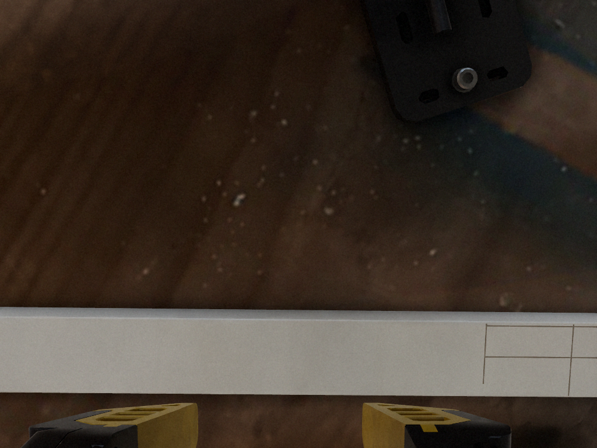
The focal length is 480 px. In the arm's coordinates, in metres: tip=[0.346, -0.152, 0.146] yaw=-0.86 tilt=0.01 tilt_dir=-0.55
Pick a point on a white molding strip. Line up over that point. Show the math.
White molding strip: pixel (544, 338)
Spot straight below the gripper: (283, 351)
Gap right in the image ≈ 0.134 m
Gap up in the image ≈ 0.007 m
Image right, in the arm's axes = (cos(yaw), sin(yaw)) = (cos(-0.86), sin(-0.86)) = (0.652, -0.758)
Image up, in the arm's axes = (-sin(yaw), cos(yaw)) = (0.758, 0.652)
Move = gap right × image right + gap up × image up = 0.134 × (0.652, -0.758) + 0.007 × (0.758, 0.652) = (0.093, -0.097) m
New position = tip + move = (0.346, -0.152) + (0.093, -0.097) = (0.439, -0.249) m
Distance to move = √(0.093² + (-0.097)²) = 0.134 m
Already lined up (within 0.02 m)? 0.134 ≥ 0.02, so no
